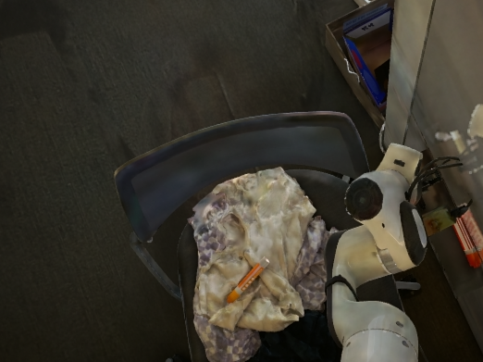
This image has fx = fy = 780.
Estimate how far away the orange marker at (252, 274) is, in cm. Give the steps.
True size ≈ 9.8 cm
Edges: (236, 292), (267, 259)
Apparent size = √((267 - 236)² + (292 - 259)²) = 45 px
Depth = focal length × true size / apparent size = 780 × 9.8 / 45 = 169.9 cm
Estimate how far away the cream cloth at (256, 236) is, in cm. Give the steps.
True size ≈ 37.1 cm
Edges: (246, 328), (264, 170)
Apparent size = √((264 - 246)² + (328 - 170)²) = 159 px
Depth = focal length × true size / apparent size = 780 × 37.1 / 159 = 182.0 cm
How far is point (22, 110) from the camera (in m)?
2.657
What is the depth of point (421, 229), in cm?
133.6
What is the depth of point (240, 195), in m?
1.826
